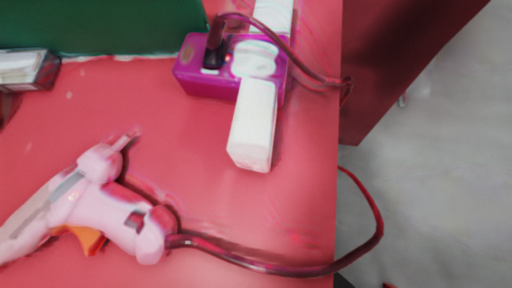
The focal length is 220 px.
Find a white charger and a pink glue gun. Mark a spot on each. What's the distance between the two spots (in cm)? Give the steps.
White charger: at (242, 139), depth ≈ 14.5 cm
Pink glue gun: at (55, 210), depth ≈ 15.9 cm
Difference across the image ≈ 14.9 cm
Depth difference = 15.9 - 14.5 = 1.4 cm
Straight-line distance = sqrt(difference across the image^2 + depth difference^2) = sqrt(14.9^2 + 1.4^2) = 15.0 cm
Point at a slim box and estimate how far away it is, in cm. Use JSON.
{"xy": [11, 62], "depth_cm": 21.7}
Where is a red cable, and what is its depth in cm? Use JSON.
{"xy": [309, 273], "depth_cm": 14.1}
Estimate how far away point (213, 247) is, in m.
0.152
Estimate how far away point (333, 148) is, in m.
0.186
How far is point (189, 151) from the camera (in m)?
0.194
